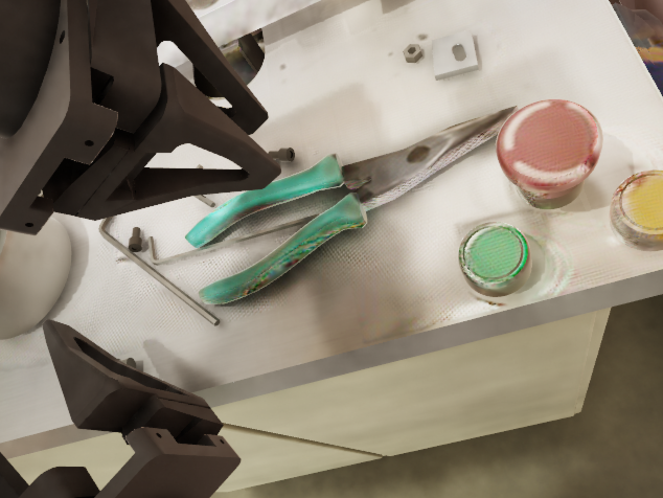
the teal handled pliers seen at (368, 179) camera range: 10.9 inches
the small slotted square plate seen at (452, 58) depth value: 11.4 inches
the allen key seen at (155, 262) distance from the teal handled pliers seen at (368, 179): 5.0 inches
